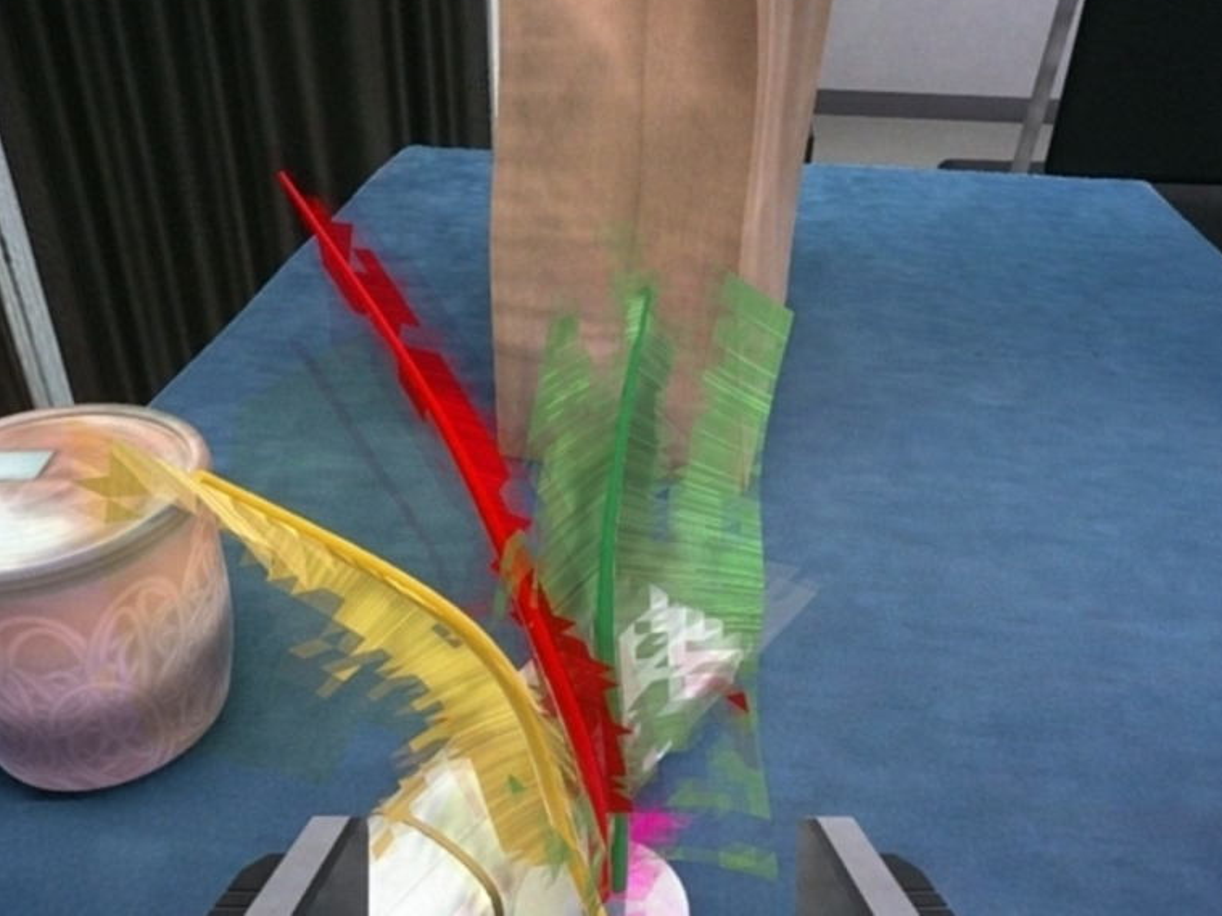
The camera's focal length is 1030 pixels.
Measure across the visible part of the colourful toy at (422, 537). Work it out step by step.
Physical size ~ 12.2 cm
Opposite edges: (412, 891), (432, 198)
Apparent size = sqrt((432 - 412)**2 + (891 - 198)**2) = 693 px
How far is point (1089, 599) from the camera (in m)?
0.38
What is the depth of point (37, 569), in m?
0.24
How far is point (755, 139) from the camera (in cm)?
35.9
